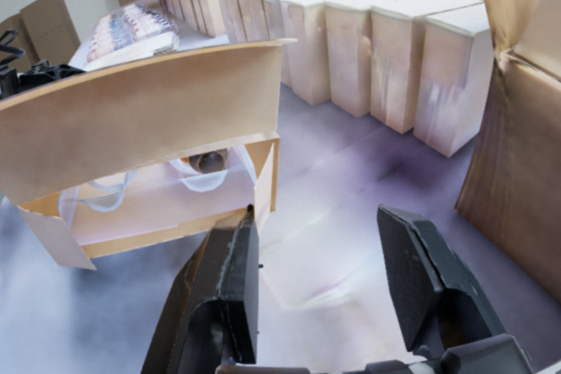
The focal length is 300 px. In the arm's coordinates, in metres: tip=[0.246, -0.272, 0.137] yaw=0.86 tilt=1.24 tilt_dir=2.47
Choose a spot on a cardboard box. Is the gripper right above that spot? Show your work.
Cardboard box: at (310, 39)
Spot straight below the gripper: (322, 274)
Offset right in the image ≈ 0.009 m, ignoring height (the point only appears left of the landing spot because of the viewpoint)
Offset up in the image ≈ 0.153 m
Image right, in the arm's axes = (cos(yaw), sin(yaw)) = (cos(0.86), sin(0.86)) = (0.652, 0.758)
Image up, in the arm's axes = (-sin(yaw), cos(yaw)) = (-0.758, 0.652)
Move = offset right × image right + offset up × image up = 0.009 × (0.652, 0.758) + 0.153 × (-0.758, 0.652) = (-0.110, 0.107) m
Target = tip + move = (0.246, -0.272) + (-0.110, 0.107) = (0.136, -0.165) m
Distance to move = √((-0.110)² + 0.107²) = 0.153 m
Lined up (within 0.02 m)? 0.153 ≥ 0.02, so no
